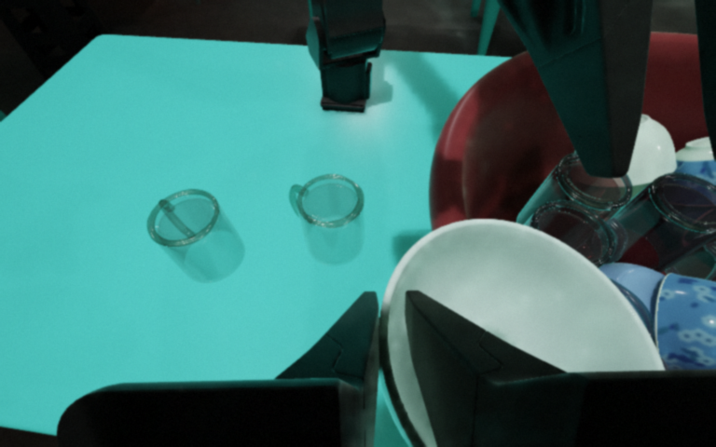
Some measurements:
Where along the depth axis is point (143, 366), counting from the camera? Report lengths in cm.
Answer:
28.9 cm
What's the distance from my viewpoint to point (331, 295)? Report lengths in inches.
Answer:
12.8 in
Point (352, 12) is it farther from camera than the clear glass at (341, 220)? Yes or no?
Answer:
yes
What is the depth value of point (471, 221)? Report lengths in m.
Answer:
0.111 m
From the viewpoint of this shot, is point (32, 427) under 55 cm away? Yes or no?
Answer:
yes
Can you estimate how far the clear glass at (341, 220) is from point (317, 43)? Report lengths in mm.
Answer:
232 mm
